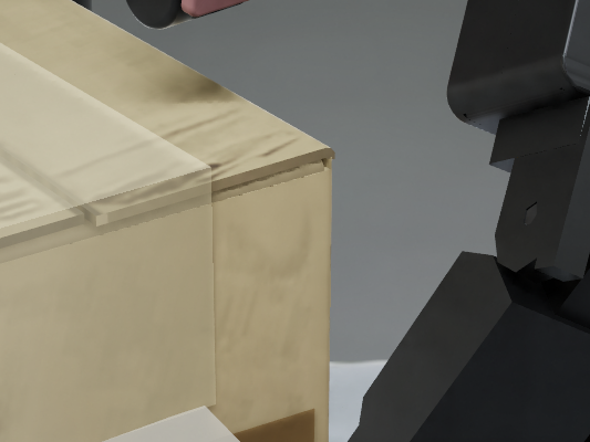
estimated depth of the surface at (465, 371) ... 46.6 centimeters
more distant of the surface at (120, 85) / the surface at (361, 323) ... the surface at (361, 323)
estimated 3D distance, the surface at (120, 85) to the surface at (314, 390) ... 7.7 centimeters
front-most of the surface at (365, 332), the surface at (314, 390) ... the surface at (314, 390)
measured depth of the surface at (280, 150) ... 56.7 centimeters
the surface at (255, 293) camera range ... 57.2 centimeters
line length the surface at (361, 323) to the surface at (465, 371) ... 200.7 centimeters
